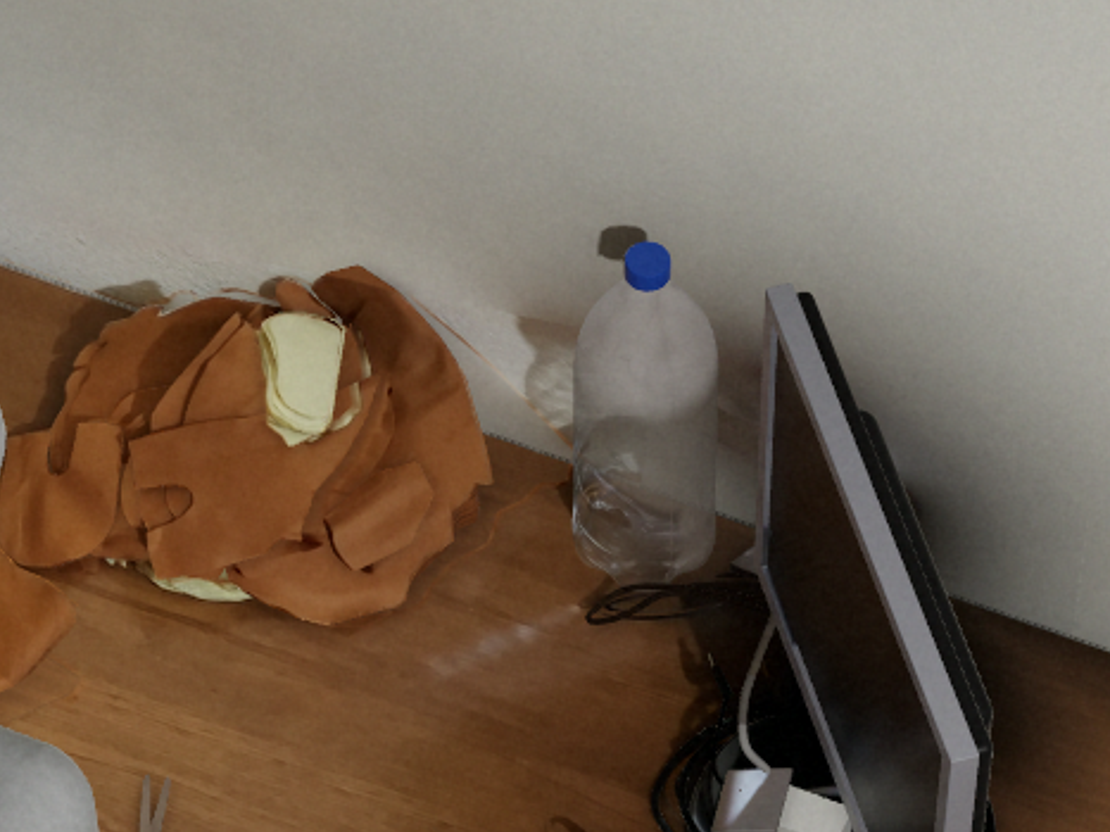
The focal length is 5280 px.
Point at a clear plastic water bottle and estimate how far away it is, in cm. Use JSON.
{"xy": [616, 429], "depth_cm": 353.2}
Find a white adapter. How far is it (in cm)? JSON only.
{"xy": [768, 802], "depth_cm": 350.5}
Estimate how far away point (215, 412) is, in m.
3.706
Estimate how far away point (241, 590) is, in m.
3.694
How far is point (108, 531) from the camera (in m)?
3.706
